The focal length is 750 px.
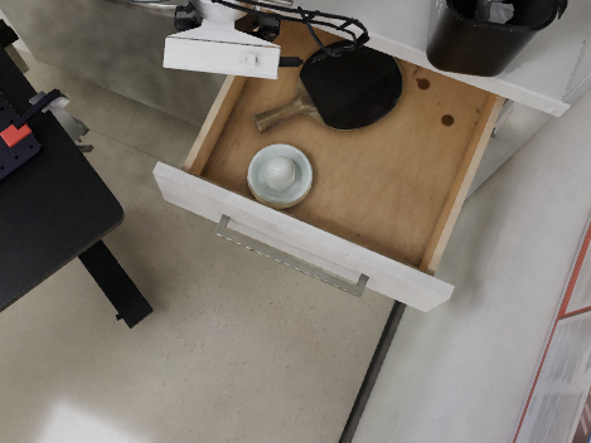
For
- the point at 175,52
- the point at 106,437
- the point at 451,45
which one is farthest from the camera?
the point at 106,437

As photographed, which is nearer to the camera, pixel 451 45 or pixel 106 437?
pixel 451 45

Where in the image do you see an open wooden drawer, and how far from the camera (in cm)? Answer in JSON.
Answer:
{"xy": [408, 203], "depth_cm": 120.6}

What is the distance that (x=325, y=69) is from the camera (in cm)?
124.1

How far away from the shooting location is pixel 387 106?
4.049 ft

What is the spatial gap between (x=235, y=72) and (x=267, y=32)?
118 millimetres

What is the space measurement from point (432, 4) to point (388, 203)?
307mm

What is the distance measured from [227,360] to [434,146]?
83.5 centimetres

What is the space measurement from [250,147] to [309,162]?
101 millimetres

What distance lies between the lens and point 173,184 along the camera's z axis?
108.5 cm

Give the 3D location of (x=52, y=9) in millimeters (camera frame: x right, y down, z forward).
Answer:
(-501, -440, 1491)

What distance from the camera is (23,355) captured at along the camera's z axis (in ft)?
5.87

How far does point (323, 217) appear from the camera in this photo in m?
1.19

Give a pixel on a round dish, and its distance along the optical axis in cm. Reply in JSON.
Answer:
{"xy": [274, 171], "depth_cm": 114.3}

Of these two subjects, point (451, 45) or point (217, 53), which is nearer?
point (217, 53)

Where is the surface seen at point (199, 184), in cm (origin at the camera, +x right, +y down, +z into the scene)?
(-13.8, -5.4, 106.7)

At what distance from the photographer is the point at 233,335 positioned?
6.011ft

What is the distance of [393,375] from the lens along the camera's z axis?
1.52 m

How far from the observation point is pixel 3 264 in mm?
1003
